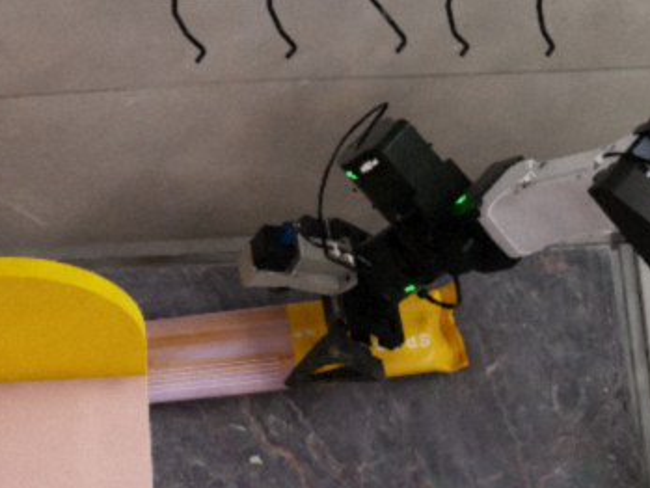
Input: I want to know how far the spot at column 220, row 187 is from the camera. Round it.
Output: around 3.6 m
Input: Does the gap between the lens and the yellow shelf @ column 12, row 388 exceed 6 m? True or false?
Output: false
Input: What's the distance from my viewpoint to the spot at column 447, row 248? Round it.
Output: around 3.3 m
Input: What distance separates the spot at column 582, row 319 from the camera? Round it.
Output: around 3.6 m
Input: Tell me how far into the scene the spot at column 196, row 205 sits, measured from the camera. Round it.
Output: around 3.6 m
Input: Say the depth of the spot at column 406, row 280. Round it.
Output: around 3.4 m
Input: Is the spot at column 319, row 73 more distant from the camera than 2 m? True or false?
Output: true
